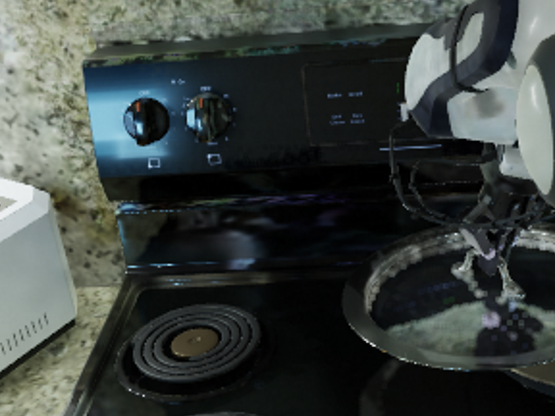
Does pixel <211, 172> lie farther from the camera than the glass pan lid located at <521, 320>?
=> yep
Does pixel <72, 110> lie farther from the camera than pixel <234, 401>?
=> yep
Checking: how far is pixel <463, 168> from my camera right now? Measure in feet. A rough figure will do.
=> 5 feet
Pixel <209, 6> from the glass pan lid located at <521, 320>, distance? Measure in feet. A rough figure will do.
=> 2 feet
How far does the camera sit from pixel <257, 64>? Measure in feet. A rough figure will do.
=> 5 feet
